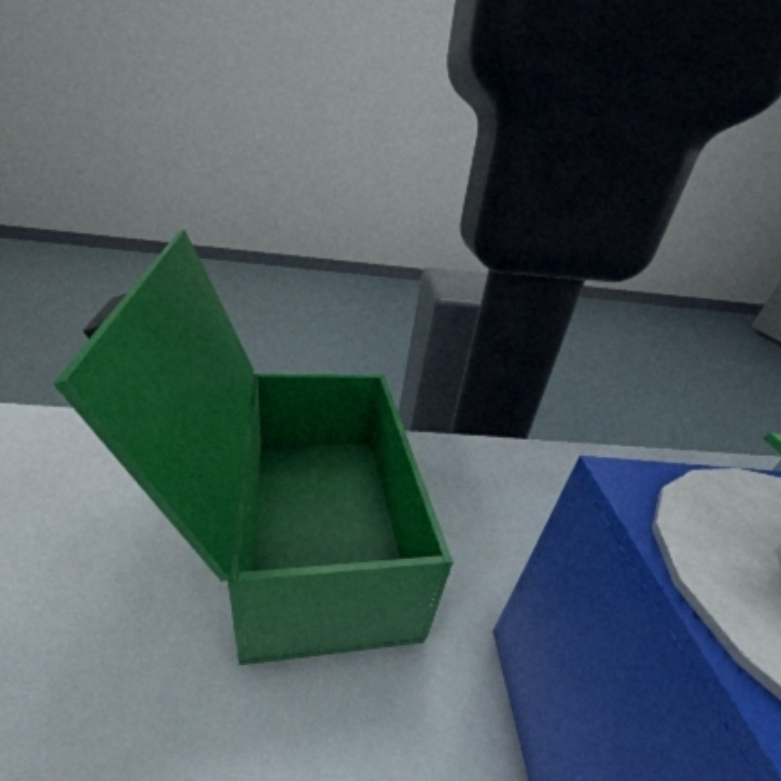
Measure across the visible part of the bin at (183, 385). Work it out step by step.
True size ≈ 21.2 cm
Edge pixels: (146, 271), (395, 646)
Size in pixels = √((395 − 146)² + (646 − 271)²) = 450 px
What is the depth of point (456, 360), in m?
0.785
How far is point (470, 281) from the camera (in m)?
0.824
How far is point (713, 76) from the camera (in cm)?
37.5
